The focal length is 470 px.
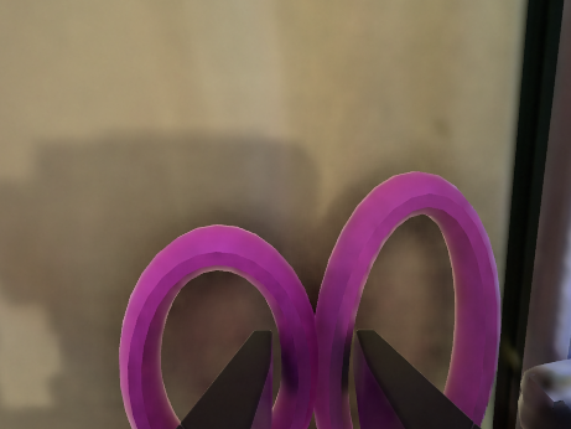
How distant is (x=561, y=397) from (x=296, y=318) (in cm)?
6.1

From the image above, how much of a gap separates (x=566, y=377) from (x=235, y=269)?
80mm

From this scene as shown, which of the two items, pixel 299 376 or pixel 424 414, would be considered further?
pixel 299 376

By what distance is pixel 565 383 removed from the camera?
0.106m

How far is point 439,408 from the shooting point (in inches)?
2.94

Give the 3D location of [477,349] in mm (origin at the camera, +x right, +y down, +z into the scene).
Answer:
(41, 29, 101)

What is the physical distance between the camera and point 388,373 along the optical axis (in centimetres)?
8.5

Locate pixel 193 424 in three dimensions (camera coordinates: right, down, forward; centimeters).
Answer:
(-1.4, 3.1, 7.1)

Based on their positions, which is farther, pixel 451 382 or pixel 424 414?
pixel 451 382

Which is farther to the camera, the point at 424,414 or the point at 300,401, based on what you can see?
the point at 300,401

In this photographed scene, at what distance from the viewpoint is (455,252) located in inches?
3.83

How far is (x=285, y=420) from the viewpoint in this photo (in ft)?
0.333

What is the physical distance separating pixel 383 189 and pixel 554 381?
0.062m

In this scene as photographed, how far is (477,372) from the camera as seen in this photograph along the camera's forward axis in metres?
0.102

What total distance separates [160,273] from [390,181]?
4.8 cm

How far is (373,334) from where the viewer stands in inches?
3.94

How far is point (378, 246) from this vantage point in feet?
0.297
